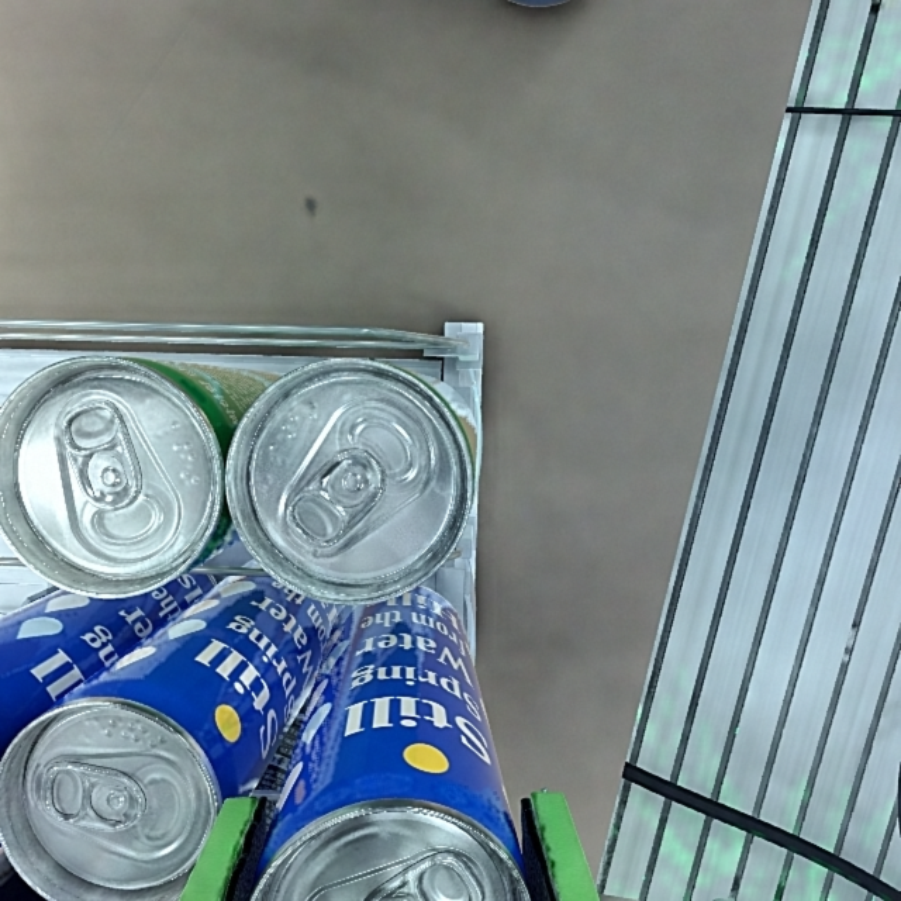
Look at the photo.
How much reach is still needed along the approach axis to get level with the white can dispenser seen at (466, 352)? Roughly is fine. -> 4 in
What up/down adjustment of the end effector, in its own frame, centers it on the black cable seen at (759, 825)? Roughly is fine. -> Down by 7 in
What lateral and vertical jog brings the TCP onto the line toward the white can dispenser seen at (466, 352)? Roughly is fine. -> Right by 1 in and up by 4 in
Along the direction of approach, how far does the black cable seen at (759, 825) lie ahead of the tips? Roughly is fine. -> 8 in
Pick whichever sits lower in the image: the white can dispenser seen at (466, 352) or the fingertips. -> The fingertips
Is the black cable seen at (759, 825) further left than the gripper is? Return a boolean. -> False
